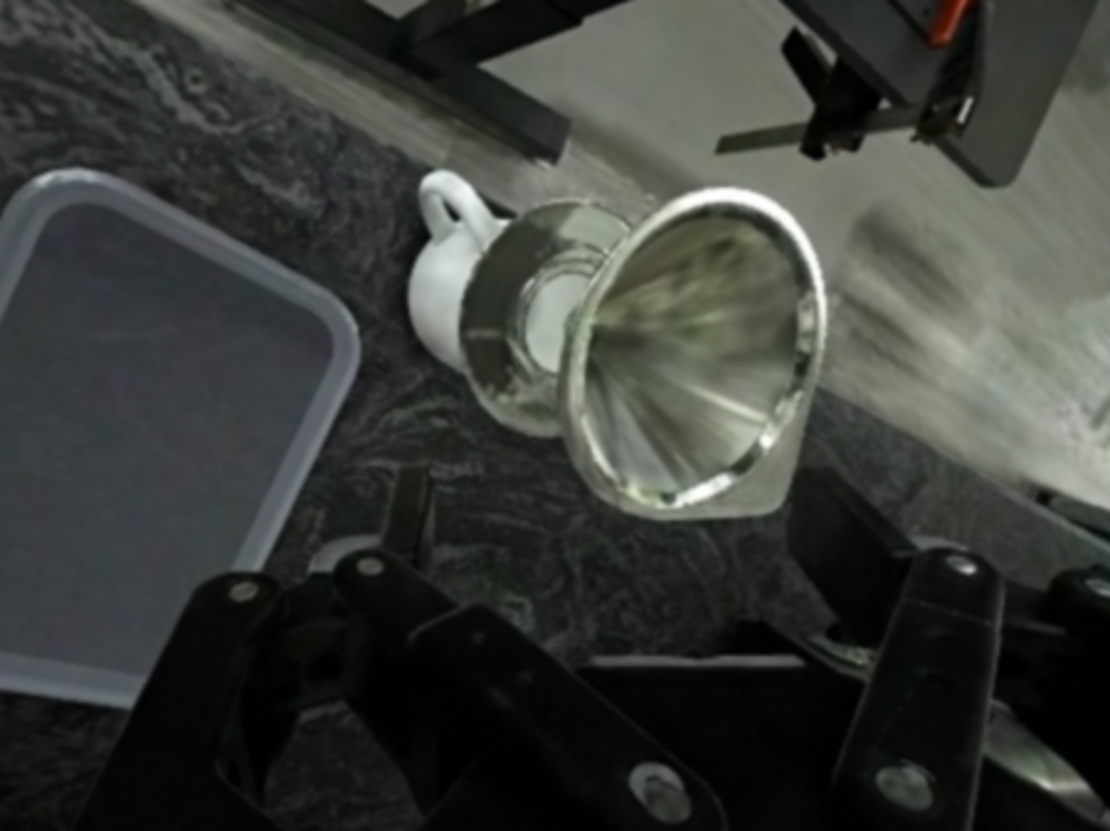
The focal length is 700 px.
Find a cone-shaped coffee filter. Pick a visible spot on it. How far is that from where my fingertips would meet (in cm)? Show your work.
Where the fingertips would meet: at (604, 480), depth ≈ 17.0 cm
Cone-shaped coffee filter: at (649, 415), depth ≈ 27.2 cm
Forward = object depth − fingertip depth = 27.2 − 17.0 = 10.2 cm
Right of the fingertips ≈ 3.4 cm
Down from the fingertips ≈ -1.9 cm
Straight-line distance = √(forward² + right² + down²) = √(10.2² + 3.4² + (-1.9)²) = 10.9 cm
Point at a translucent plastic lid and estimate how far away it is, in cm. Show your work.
Position in the image: (129, 326)
Opposite edges: (0, 690), (209, 226)
Apparent size = √((209 − 0)² + (690 − 226)²) = 509 px
True size ≈ 22.0 cm
Distance = focal length × true size ÷ apparent size = 700 × 22.0 ÷ 509 = 30.3 cm
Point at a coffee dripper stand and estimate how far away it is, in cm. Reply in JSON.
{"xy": [534, 242], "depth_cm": 27.8}
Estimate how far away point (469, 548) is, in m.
0.421
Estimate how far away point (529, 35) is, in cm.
82.2
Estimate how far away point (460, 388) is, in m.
0.385
